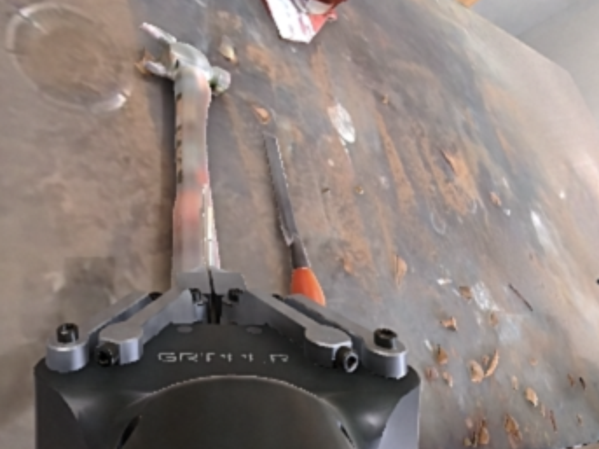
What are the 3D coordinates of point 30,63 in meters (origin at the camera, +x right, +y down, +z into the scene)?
(-0.186, -0.110, 0.276)

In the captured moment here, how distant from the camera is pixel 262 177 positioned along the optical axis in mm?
408

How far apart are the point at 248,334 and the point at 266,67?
1.249 feet

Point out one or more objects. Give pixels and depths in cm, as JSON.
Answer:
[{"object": "orange handled chisel", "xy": [285, 214], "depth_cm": 39.9}]

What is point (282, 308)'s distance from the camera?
14.2 centimetres

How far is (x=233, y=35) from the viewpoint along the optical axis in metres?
0.45

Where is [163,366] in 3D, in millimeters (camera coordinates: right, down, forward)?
(-35, 34, 115)

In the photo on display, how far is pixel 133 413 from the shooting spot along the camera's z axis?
92 mm

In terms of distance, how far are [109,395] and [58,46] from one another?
290 millimetres

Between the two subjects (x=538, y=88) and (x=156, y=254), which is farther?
(x=538, y=88)

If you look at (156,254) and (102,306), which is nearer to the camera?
(102,306)

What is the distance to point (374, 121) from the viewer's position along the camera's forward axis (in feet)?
1.89

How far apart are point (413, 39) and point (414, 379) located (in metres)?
0.72

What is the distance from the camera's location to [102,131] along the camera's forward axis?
30.3cm

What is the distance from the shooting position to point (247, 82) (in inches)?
17.15

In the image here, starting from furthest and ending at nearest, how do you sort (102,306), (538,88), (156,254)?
(538,88) > (156,254) > (102,306)

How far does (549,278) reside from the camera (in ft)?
2.42

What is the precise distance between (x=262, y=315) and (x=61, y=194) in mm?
190
